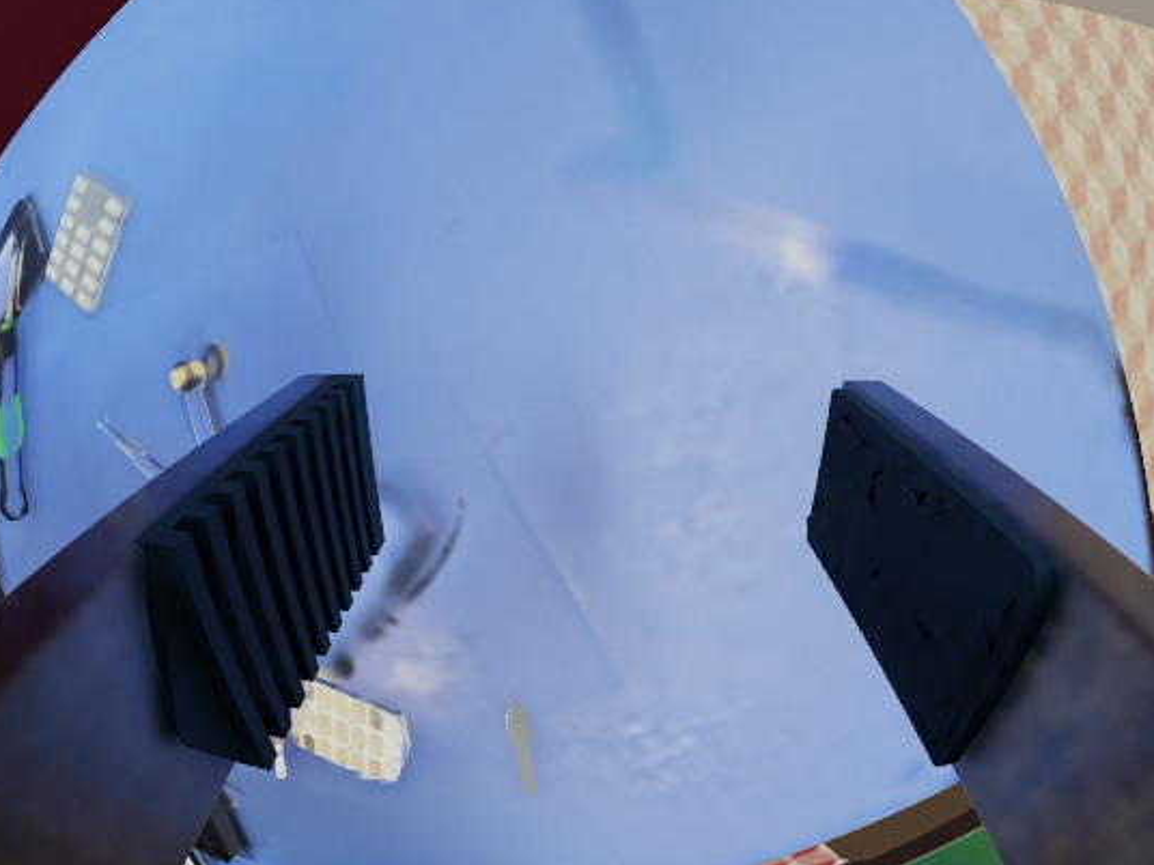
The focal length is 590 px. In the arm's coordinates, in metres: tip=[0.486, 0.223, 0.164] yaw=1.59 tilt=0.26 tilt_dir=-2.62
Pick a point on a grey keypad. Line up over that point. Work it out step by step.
Grey keypad: at (95, 207)
Going straight down, the gripper lands at: (626, 399)
Gap right in the picture ~ -0.206 m
Gap up in the picture ~ 0.073 m
Picture right, in the arm's axes = (cos(yaw), sin(yaw)) = (cos(1.59), sin(1.59)) = (-0.019, 1.000)
Picture up, in the arm's axes = (-sin(yaw), cos(yaw)) = (-1.000, -0.019)
Move = gap right * picture right + gap up * picture up = -0.206 * (-0.019, 1.000) + 0.073 * (-1.000, -0.019) = (-0.069, -0.207) m
Goal = tip + move = (0.486, 0.223) + (-0.069, -0.207) = (0.417, 0.016) m
Distance to move = sqrt((-0.069)**2 + (-0.207)**2) = 0.218 m
Lined up before the move (within 0.02 m)? 0.218 >= 0.02, so no
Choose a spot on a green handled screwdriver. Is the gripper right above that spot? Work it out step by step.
Green handled screwdriver: at (7, 420)
Going straight down, the gripper lands at: (626, 399)
Gap right in the picture ~ -0.269 m
Gap up in the picture ~ -0.014 m
Picture right, in the arm's axes = (cos(yaw), sin(yaw)) = (cos(1.59), sin(1.59)) = (-0.019, 1.000)
Picture up, in the arm's axes = (-sin(yaw), cos(yaw)) = (-1.000, -0.019)
Move = gap right * picture right + gap up * picture up = -0.269 * (-0.019, 1.000) + (-0.014) * (-1.000, -0.019) = (0.019, -0.269) m
Goal = tip + move = (0.486, 0.223) + (0.019, -0.269) = (0.505, -0.046) m
Distance to move = sqrt(0.019**2 + (-0.269)**2) = 0.270 m
Lined up (within 0.02 m)? 0.270 >= 0.02, so no
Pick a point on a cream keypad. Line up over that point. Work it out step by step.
Cream keypad: at (373, 732)
Going straight down, the gripper lands at: (626, 399)
Gap right in the picture ~ -0.083 m
Gap up in the picture ~ -0.117 m
Picture right, in the arm's axes = (cos(yaw), sin(yaw)) = (cos(1.59), sin(1.59)) = (-0.019, 1.000)
Picture up, in the arm's axes = (-sin(yaw), cos(yaw)) = (-1.000, -0.019)
Move = gap right * picture right + gap up * picture up = -0.083 * (-0.019, 1.000) + (-0.117) * (-1.000, -0.019) = (0.119, -0.081) m
Goal = tip + move = (0.486, 0.223) + (0.119, -0.081) = (0.605, 0.142) m
Distance to move = sqrt(0.119**2 + (-0.081)**2) = 0.144 m
Lined up before the move (within 0.02 m)? 0.144 >= 0.02, so no
